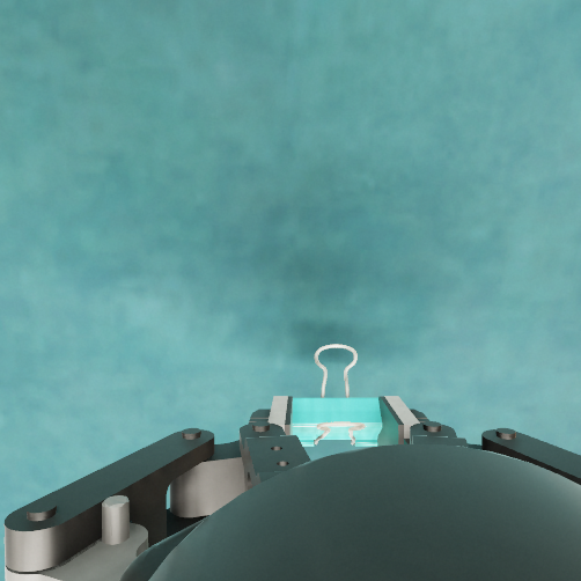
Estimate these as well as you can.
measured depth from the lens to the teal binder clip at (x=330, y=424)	163 mm
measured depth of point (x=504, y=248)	215 mm
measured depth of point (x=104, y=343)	230 mm
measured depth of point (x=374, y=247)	216 mm
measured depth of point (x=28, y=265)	220 mm
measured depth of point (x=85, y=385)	237 mm
